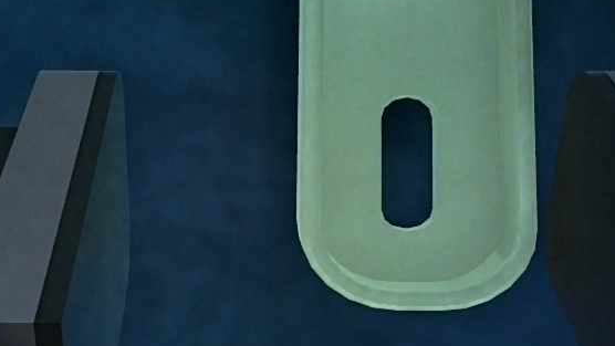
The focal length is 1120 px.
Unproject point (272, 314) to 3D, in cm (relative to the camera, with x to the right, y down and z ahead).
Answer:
(-0.4, 1.8, 14.4)

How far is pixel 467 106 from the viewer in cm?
11.9

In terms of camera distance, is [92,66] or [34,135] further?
[92,66]

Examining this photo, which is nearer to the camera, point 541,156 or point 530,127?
point 530,127

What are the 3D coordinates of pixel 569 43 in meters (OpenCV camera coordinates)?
(0.033, -0.016, 0.143)

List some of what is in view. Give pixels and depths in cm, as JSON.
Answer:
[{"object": "light green dustpan", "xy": [429, 9], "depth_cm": 11.9}]

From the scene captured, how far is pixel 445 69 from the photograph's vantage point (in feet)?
0.391

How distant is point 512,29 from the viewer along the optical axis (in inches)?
4.45

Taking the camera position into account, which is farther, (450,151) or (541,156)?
(541,156)

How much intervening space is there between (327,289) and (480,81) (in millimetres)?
38

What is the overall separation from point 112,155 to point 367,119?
0.120 ft

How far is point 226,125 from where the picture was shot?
0.142m

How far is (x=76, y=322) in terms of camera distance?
2.78 inches

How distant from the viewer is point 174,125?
0.142m

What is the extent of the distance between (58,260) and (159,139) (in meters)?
0.073

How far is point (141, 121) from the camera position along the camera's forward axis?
0.464 ft

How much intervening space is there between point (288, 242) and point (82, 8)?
0.040 m

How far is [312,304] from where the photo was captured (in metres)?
0.144
